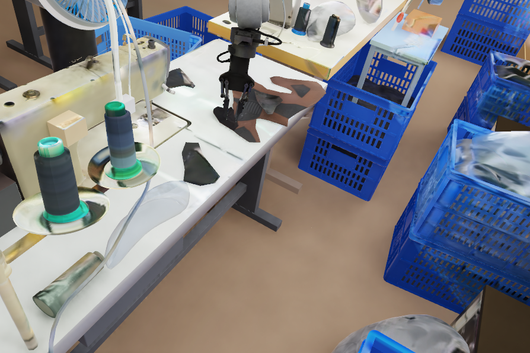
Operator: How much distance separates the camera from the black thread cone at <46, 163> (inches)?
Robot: 19.7
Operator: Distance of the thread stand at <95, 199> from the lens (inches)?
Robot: 23.8
